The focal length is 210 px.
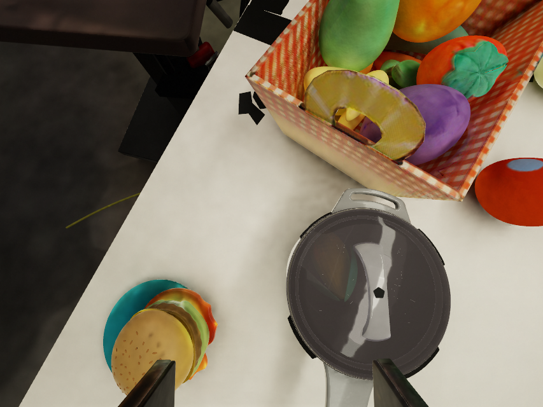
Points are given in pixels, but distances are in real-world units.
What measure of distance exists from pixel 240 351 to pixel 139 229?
171mm

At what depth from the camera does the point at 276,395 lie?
0.682 ft

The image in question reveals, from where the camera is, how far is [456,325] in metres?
0.214

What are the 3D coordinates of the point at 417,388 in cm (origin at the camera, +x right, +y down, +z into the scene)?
(14.4, 18.2, 20.5)

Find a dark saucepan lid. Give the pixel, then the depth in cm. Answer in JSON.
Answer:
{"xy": [334, 274], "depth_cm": 13.8}

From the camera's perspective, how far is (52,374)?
21.7 cm

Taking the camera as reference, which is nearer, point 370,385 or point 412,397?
point 412,397

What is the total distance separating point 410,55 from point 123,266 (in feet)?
1.420

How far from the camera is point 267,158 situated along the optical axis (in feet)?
0.834

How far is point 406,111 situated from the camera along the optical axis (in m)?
0.118

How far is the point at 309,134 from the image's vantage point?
0.200m

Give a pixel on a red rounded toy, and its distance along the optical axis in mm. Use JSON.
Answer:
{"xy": [518, 188], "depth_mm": 185}

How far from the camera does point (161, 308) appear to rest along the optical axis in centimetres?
18.1

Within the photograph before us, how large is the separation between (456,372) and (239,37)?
0.462m

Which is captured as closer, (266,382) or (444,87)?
(444,87)

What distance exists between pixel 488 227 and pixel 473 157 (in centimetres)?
14.3

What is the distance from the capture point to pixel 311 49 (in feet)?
0.675

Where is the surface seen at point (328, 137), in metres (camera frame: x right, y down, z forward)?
(0.048, -0.056, 0.178)

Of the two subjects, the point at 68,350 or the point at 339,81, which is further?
the point at 68,350
